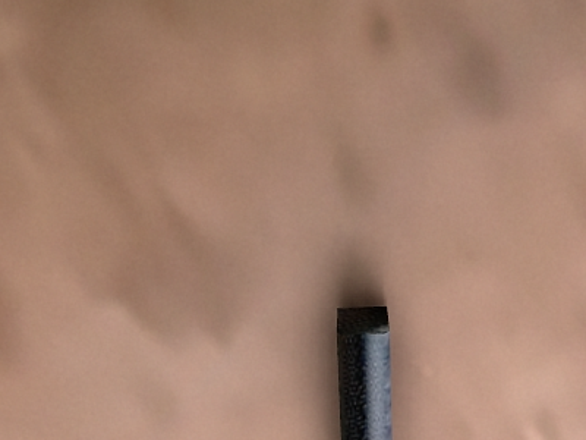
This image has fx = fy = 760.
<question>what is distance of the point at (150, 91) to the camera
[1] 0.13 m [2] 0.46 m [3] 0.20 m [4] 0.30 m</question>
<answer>1</answer>
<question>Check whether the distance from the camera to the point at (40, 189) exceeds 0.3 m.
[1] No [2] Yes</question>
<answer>1</answer>
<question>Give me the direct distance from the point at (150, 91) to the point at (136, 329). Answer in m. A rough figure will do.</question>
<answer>0.04 m</answer>
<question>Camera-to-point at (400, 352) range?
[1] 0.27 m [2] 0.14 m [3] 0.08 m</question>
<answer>2</answer>
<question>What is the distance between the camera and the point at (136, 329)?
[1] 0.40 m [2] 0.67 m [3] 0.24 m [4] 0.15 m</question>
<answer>4</answer>
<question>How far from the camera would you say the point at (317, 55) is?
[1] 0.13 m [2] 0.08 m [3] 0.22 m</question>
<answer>1</answer>
